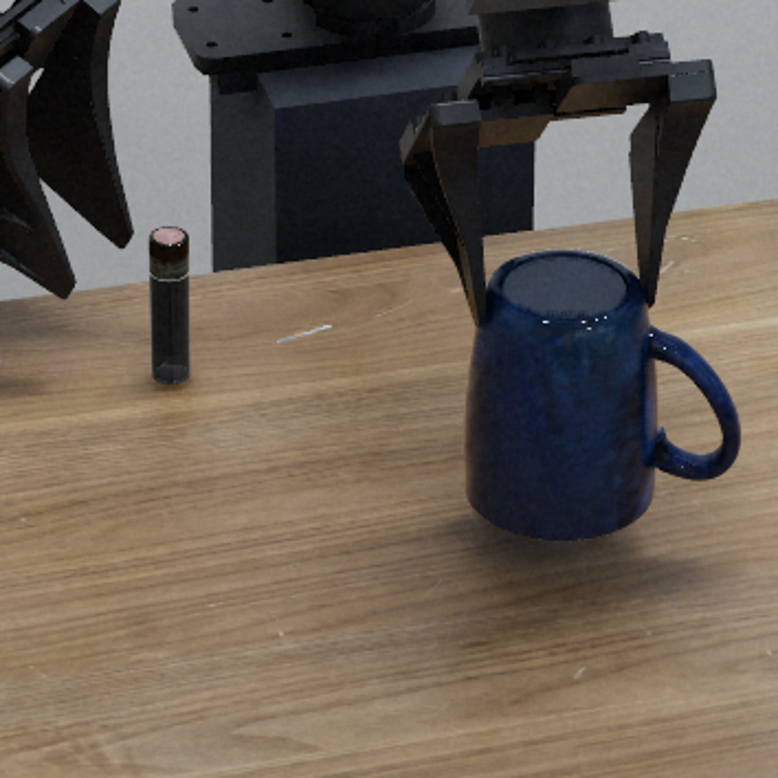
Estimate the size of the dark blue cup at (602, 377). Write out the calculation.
Actual size: about 12.2 cm
Endpoints: (602, 255), (602, 536)
Apparent size = 536 - 255 = 281 px
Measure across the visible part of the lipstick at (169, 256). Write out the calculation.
Actual size: about 2.5 cm
Endpoints: (169, 226), (169, 281)
Apparent size = 281 - 226 = 55 px
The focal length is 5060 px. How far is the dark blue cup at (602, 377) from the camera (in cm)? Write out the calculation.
Depth = focal length * actual size / apparent size = 5060 * 12.2 / 281 = 219.7 cm
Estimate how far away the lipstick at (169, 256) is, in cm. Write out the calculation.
Depth = focal length * actual size / apparent size = 5060 * 2.5 / 55 = 230.0 cm
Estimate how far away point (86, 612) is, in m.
2.192
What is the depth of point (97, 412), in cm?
232.9
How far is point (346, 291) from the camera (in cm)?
242.6
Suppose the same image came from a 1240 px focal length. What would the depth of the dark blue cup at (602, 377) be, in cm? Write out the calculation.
Depth = focal length * actual size / apparent size = 1240 * 12.2 / 281 = 53.8 cm
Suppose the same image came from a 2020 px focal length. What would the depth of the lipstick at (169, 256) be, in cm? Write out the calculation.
Depth = focal length * actual size / apparent size = 2020 * 2.5 / 55 = 91.8 cm
